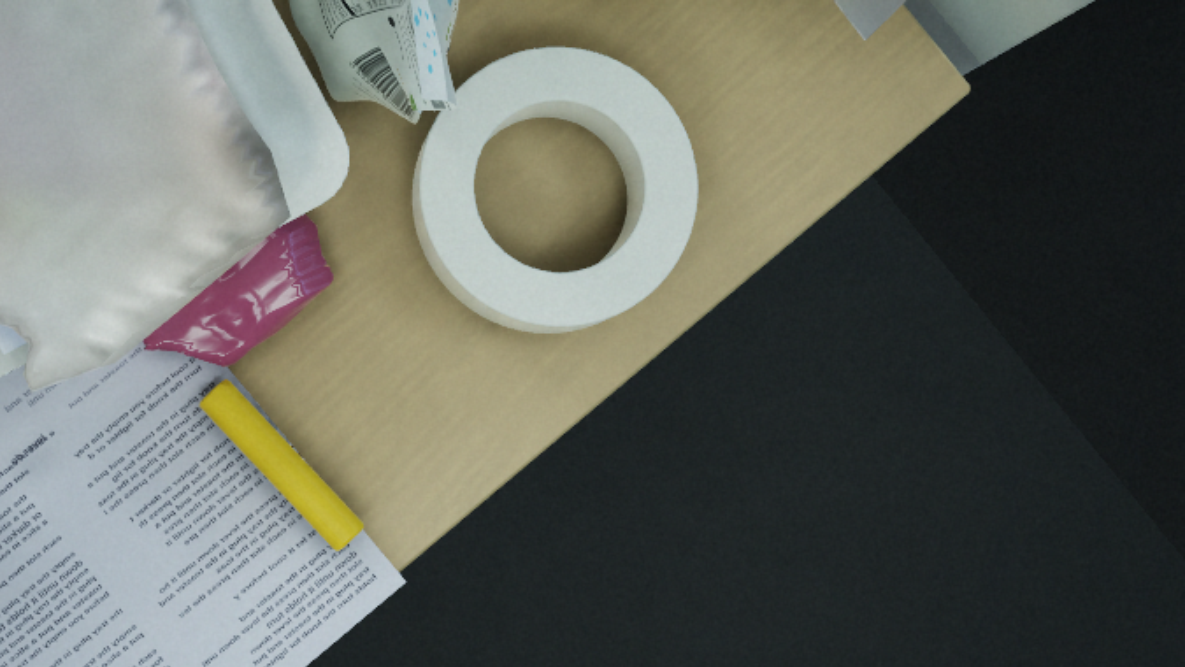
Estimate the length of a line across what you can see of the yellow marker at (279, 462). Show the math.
Physical size: about 9.7 cm
Endpoints: (210, 389), (352, 540)
Size in the image = sqrt((352 - 210)^2 + (540 - 389)^2) = 207 px
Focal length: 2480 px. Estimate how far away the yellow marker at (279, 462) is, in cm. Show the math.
Distance = focal length * physical size / size in the image = 2480 * 9.7 / 207 = 116.2 cm
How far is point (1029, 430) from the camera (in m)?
1.994
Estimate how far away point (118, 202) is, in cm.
106.9
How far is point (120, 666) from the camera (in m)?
1.175
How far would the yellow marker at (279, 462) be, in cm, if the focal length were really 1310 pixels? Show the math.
Distance = focal length * physical size / size in the image = 1310 * 9.7 / 207 = 61.4 cm
